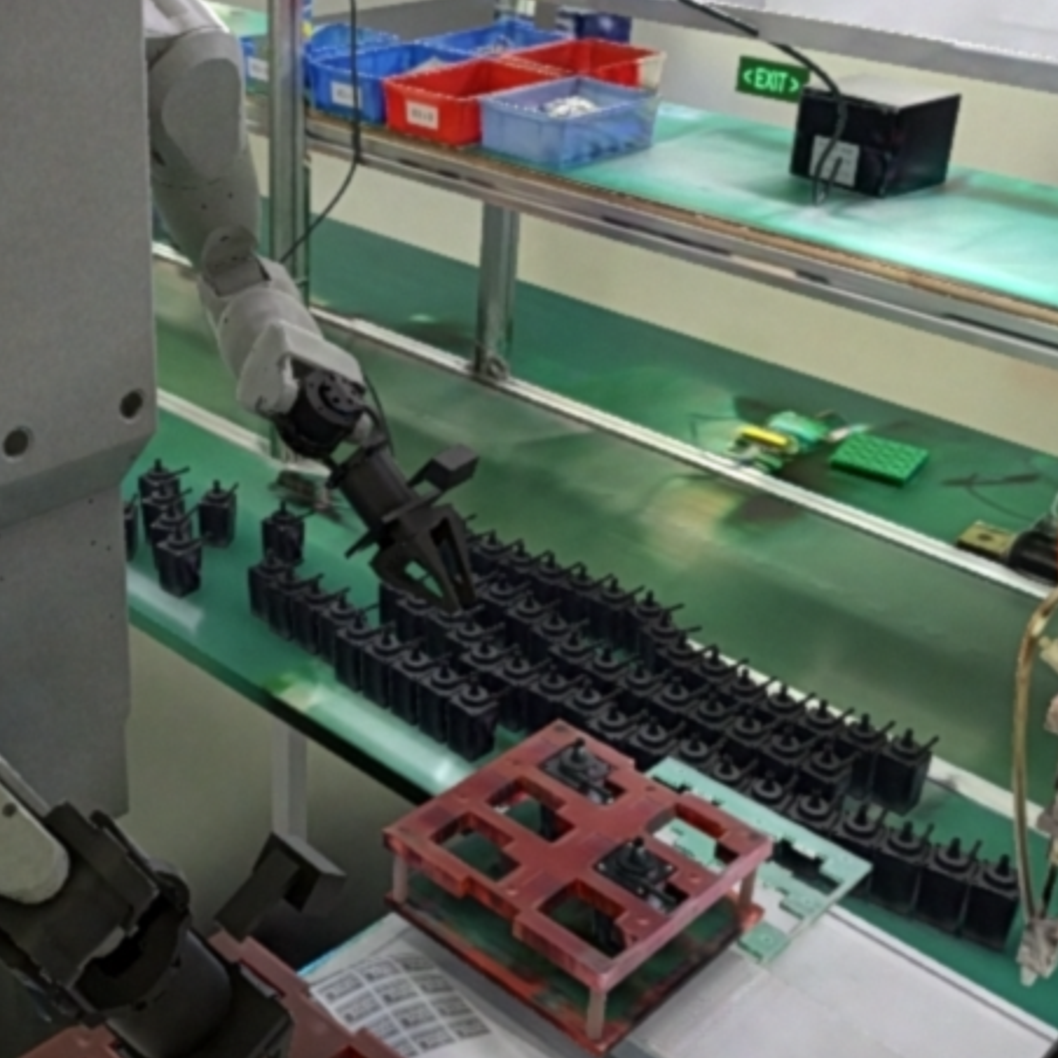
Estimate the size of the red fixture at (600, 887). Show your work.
Real size ≈ 22.2 cm
Endpoints: (455, 784), (709, 964)
Size in pixels = √((709 − 455)² + (964 − 784)²) = 311 px
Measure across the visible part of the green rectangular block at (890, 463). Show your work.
Real size ≈ 11.7 cm
Endpoints: (840, 449), (919, 471)
Size in pixels = √((919 − 840)² + (471 − 449)²) = 82 px
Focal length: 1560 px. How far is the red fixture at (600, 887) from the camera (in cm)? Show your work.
Distance from the camera = focal length × real size ÷ size in pixels = 1560 × 22.2 ÷ 311 = 111.4 cm
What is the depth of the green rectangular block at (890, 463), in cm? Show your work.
Distance from the camera = focal length × real size ÷ size in pixels = 1560 × 11.7 ÷ 82 = 222.6 cm
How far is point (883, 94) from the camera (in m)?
1.754
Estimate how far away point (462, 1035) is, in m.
1.066
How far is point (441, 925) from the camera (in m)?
1.140
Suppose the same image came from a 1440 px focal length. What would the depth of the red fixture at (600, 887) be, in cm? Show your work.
Distance from the camera = focal length × real size ÷ size in pixels = 1440 × 22.2 ÷ 311 = 102.8 cm
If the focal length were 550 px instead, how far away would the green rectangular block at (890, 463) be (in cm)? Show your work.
Distance from the camera = focal length × real size ÷ size in pixels = 550 × 11.7 ÷ 82 = 78.5 cm
